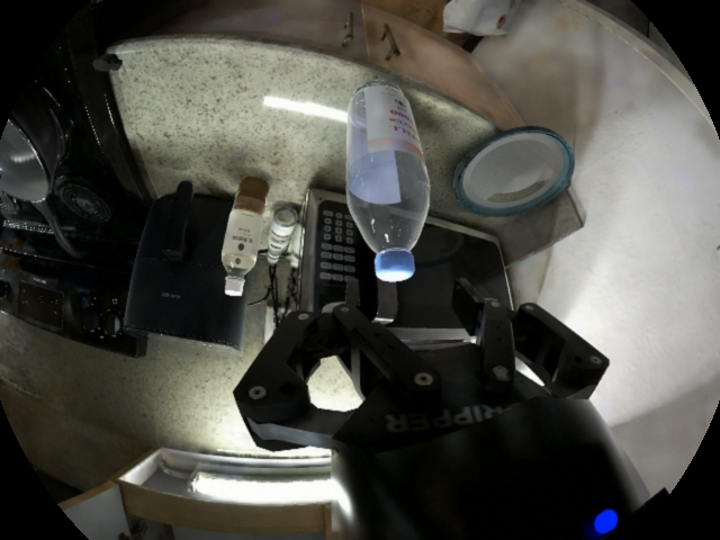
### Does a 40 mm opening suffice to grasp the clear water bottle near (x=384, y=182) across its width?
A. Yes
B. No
B

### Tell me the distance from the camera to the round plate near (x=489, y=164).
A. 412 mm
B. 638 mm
A

